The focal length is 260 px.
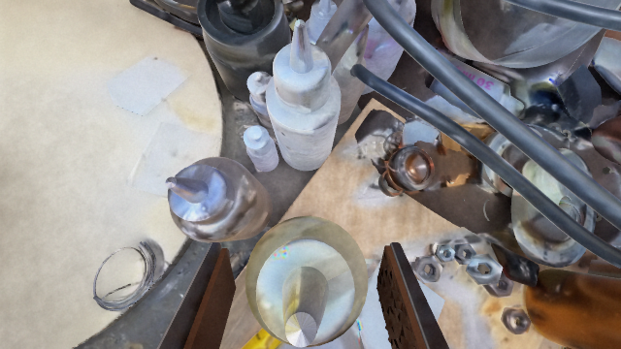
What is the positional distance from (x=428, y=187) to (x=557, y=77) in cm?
14.0

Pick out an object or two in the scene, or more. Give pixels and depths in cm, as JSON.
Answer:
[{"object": "translucent ring", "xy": [580, 35], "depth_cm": 18.1}, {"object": "white sheet", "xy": [145, 85], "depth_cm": 24.0}]

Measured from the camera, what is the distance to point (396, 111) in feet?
0.782

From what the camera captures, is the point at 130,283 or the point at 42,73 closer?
the point at 130,283

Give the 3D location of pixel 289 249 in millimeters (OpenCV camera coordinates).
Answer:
(-6, 22, 78)

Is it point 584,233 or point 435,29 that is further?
point 435,29

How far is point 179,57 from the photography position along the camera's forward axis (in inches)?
9.84

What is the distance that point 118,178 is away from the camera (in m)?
0.221

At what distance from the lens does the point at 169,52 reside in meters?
0.251

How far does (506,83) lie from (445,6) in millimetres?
89

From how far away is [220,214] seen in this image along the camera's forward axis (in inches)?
4.94

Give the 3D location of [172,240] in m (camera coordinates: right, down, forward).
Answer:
(-0.110, 0.053, 0.211)

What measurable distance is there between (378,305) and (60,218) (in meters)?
0.254

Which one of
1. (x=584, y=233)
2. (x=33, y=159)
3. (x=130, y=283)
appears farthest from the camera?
(x=33, y=159)

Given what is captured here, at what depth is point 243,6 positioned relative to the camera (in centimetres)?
16.6

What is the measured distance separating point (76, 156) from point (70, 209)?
0.045 m

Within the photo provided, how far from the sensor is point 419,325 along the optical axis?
7.5 centimetres

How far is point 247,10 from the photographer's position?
0.547 feet
